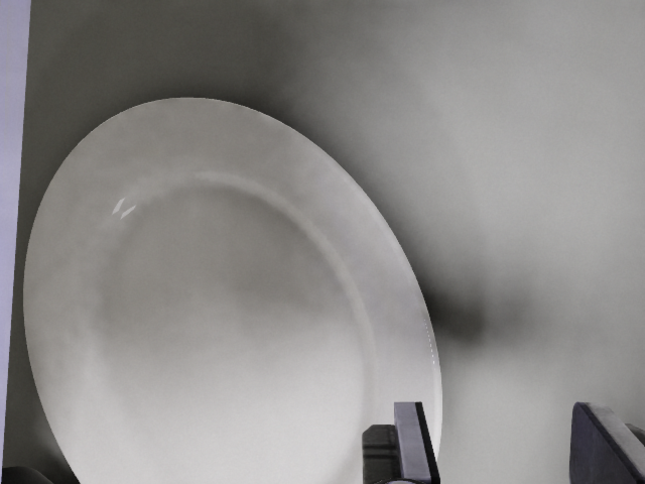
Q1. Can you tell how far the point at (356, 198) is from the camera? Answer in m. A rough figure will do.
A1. 0.21 m

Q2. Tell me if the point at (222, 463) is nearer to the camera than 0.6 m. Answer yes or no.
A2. Yes

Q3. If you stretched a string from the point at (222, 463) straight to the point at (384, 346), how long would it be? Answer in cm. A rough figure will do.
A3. 10 cm

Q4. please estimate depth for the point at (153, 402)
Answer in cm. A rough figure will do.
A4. 29 cm

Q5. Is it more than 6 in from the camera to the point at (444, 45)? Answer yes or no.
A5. Yes

